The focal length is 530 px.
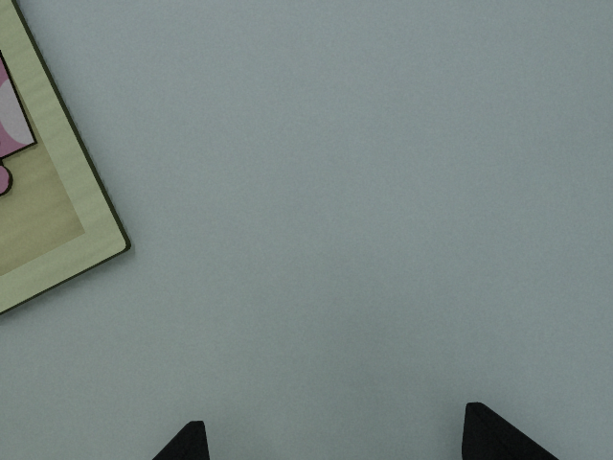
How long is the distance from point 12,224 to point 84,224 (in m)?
0.022

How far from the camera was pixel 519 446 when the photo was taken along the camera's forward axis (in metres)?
0.085

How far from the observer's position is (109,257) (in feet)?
0.477

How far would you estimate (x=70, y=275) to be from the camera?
146 millimetres

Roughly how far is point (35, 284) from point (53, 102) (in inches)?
1.99

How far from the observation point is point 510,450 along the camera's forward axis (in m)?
0.083

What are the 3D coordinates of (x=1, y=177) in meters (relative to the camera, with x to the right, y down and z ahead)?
(-0.085, -0.014, 0.148)

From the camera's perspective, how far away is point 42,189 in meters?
0.150

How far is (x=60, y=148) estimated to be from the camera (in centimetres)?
14.8

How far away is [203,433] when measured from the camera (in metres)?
0.107

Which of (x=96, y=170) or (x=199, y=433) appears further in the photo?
(x=96, y=170)

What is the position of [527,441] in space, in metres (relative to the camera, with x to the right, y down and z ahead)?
(0.036, 0.034, 0.086)

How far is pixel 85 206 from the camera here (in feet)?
0.480

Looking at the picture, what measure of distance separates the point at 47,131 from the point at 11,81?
1.8 centimetres

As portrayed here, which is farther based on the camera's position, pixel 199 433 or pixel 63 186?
pixel 63 186

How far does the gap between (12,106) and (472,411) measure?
14.1 centimetres

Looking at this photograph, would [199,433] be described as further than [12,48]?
No

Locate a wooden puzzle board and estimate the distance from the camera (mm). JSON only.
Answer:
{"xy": [66, 218], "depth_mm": 148}
